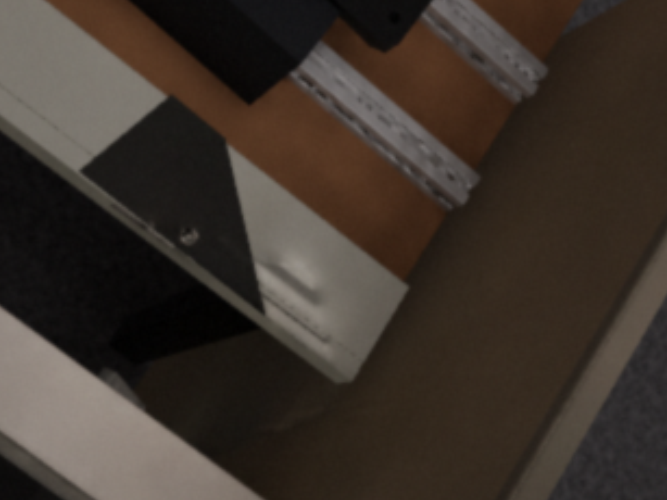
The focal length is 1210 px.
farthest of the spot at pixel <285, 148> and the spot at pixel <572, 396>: The spot at pixel <285, 148>
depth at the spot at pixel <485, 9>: 70.0 centimeters
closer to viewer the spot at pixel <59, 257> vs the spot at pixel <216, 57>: The spot at pixel <216, 57>
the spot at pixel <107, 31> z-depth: 60.5 centimeters
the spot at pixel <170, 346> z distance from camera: 100.6 centimeters
